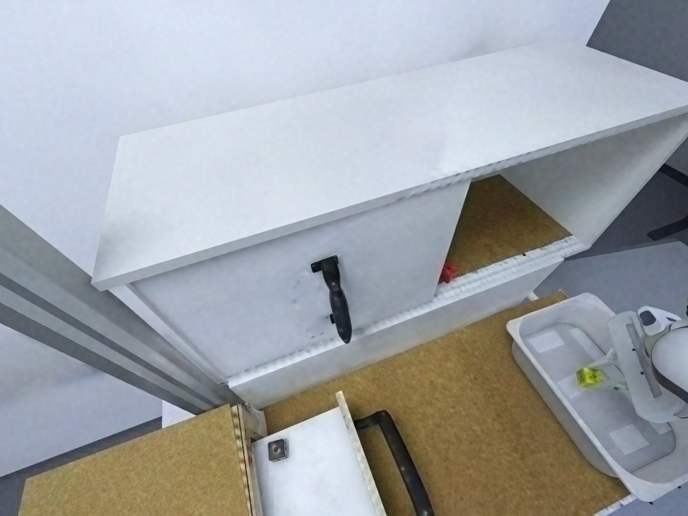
Is the point at (131, 253) more remote from the camera than the point at (192, 155)?
A) No B) Yes
A
Which one is more in the foreground, the point at (51, 270) or the point at (412, 223)?
A) the point at (51, 270) B) the point at (412, 223)
A
Looking at this photo, what's the depth of the point at (599, 457)?
A) 675 mm B) 1384 mm
A
Camera-to-point at (98, 298) range?
A) 861 mm B) 552 mm C) 226 mm D) 353 mm
D
how far apart the point at (131, 253) and the point at (412, 223)
A) 391 mm B) 763 mm
A
